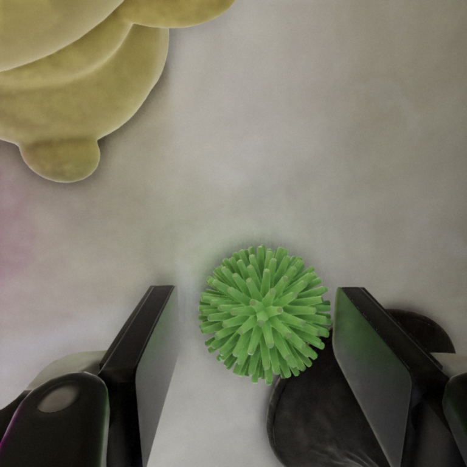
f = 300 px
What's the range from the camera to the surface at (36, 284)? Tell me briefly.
3.7 in or so.
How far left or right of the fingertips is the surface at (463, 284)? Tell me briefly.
I'd say 3.8 in to the right.
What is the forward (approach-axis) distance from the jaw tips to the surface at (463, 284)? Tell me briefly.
That'd be 1.7 in.
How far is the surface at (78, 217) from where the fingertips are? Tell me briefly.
2.4 in in a straight line.
